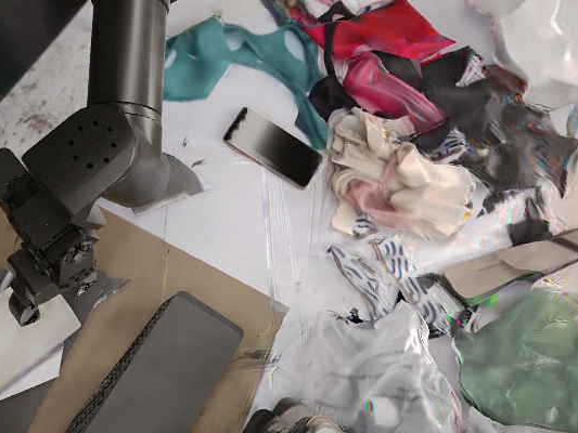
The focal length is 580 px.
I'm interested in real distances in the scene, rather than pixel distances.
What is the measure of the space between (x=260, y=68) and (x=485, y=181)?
45.5 centimetres

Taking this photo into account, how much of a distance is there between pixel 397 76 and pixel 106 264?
2.012 ft

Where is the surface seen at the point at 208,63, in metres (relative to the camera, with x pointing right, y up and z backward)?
(-0.139, 0.267, -1.017)

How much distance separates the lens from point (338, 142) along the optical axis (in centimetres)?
102.7

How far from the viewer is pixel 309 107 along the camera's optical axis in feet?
3.434

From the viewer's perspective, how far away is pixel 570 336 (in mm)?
921

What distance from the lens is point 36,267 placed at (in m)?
0.646

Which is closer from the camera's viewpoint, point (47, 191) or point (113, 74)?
point (47, 191)

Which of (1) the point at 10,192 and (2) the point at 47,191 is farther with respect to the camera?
(1) the point at 10,192

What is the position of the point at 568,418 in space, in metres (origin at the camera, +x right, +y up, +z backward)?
(0.413, -0.299, -0.862)

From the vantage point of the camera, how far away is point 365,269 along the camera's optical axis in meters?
0.965

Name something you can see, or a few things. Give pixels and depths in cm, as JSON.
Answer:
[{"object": "teal scrap", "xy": [292, 54], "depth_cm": 108.4}, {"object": "blue patterned cloth", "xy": [429, 311], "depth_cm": 98.0}, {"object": "dark grey panel", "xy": [168, 405], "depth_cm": 77.7}]

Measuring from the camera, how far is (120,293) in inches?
33.77

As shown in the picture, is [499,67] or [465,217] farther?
[499,67]

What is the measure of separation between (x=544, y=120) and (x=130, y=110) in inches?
34.81

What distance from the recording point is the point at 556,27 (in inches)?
39.60

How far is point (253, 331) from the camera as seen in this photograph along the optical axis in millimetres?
895

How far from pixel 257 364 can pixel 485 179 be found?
0.528 metres
